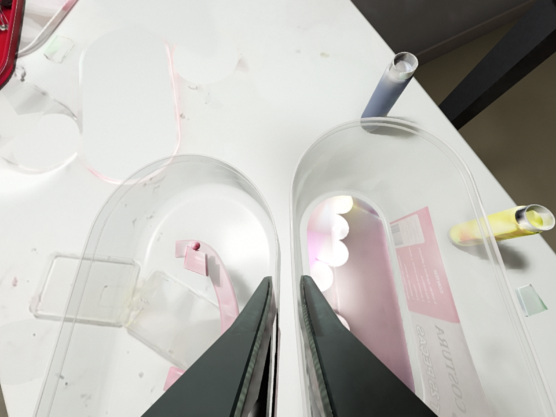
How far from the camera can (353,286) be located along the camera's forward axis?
139 millimetres

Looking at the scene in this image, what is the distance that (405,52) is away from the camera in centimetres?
13.6

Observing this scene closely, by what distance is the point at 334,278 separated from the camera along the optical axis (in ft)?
0.463

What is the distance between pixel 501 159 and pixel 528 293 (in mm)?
1339

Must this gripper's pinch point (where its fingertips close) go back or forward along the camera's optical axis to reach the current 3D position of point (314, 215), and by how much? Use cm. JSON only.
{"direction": "forward", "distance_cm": 5.8}

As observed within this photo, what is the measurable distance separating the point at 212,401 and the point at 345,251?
0.385ft

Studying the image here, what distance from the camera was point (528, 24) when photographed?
0.881ft

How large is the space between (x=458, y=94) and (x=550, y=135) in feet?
3.858

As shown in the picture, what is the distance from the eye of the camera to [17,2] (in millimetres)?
222

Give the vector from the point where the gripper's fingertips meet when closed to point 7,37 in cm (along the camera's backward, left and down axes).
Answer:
(-11.3, 22.1, -17.1)

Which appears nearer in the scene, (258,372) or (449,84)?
(258,372)

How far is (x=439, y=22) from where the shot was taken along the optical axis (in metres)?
0.935

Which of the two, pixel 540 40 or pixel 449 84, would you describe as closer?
pixel 540 40

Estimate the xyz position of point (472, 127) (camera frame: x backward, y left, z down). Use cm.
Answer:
(-106.4, -89.9, -36.6)

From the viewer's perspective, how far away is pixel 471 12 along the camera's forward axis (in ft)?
3.209

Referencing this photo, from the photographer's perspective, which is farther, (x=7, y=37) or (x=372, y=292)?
(x=7, y=37)

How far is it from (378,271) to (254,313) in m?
0.098

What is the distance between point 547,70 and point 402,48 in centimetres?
84.0

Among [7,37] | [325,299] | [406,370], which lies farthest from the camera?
[7,37]

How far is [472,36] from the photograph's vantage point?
45.09 inches

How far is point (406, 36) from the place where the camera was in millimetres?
911

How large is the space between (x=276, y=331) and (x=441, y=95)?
1413 millimetres

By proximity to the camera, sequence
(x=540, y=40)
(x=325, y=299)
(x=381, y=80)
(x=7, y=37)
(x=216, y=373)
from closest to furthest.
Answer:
(x=216, y=373)
(x=325, y=299)
(x=381, y=80)
(x=7, y=37)
(x=540, y=40)

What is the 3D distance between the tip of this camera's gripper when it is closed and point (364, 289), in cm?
6.4

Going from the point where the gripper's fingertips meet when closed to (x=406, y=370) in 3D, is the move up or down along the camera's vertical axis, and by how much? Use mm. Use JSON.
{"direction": "down", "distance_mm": 53}

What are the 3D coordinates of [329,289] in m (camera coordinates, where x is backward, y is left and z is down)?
(-0.139, -0.031, 0.048)

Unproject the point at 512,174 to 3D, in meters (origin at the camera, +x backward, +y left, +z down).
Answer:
(-1.003, -1.029, -0.144)
